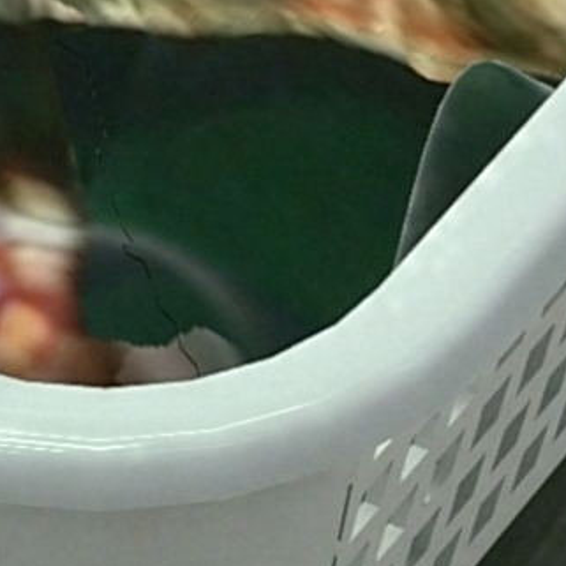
Input: How distant is the surface at 275,240 from the surface at 277,448? (in millimetres) Tell me briefly.
Output: Close to 110 mm.
Input: If I'm looking through this camera, how far away is the surface at 29,164? (in millimetres) Answer in a sentence.
Output: Its depth is about 566 mm.
Input: Estimate, in the real 3D scene, the distance from the surface at 390,231 to the surface at 457,404. (in millimetres) Tell me briefly.
Output: Roughly 45 mm.
Input: Which object lies further away from the lens, the surface at 411,265 or the surface at 390,231? Answer in a sentence.
Output: The surface at 390,231 sits farther back.
Input: farther from camera: the surface at 457,404 or the surface at 277,448? Answer in a sentence.
Output: The surface at 457,404 is the farther one.
Input: Estimate the distance from the camera to the surface at 275,240. (in millimetres) Tell me briefly.
Output: 569 mm.
